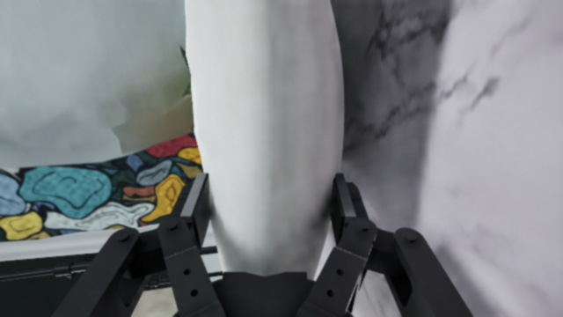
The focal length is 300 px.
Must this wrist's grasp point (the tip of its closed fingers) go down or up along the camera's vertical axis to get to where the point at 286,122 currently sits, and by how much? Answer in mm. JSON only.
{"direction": "up", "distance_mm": 30}

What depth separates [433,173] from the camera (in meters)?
0.134

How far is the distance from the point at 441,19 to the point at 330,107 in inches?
2.20

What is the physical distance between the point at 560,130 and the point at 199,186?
140 mm

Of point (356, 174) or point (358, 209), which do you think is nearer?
point (358, 209)

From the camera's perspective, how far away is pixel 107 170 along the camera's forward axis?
2.630 ft

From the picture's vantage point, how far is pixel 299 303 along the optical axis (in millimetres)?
99

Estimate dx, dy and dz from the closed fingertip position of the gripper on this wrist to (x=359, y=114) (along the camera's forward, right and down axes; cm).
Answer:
(3.8, 6.1, -4.7)

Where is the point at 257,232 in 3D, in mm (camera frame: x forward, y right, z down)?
(130, -11, 32)

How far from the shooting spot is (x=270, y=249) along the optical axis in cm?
13.3

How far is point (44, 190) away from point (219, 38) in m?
0.922

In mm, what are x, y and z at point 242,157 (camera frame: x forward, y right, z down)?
(123, -16, -1)

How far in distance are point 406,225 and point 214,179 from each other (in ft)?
0.346

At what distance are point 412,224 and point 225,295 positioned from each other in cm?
10.4

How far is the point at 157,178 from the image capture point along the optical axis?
0.829 m

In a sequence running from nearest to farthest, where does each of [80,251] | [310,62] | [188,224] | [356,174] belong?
[310,62] → [188,224] → [356,174] → [80,251]

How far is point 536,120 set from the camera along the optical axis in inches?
3.37

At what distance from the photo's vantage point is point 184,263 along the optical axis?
105 millimetres

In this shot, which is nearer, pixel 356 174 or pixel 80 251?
pixel 356 174

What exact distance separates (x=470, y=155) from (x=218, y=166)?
0.103 m

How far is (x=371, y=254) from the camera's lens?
125 mm

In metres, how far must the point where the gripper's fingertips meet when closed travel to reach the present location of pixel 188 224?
0.053

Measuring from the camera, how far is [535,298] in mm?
91

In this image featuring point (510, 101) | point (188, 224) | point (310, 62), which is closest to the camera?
point (510, 101)

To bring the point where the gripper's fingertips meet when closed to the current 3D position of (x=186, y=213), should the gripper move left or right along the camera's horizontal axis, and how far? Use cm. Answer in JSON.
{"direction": "left", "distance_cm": 3.7}

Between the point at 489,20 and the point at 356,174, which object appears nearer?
the point at 489,20

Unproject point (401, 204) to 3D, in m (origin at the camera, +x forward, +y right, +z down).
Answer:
(0.164, 0.066, 0.026)
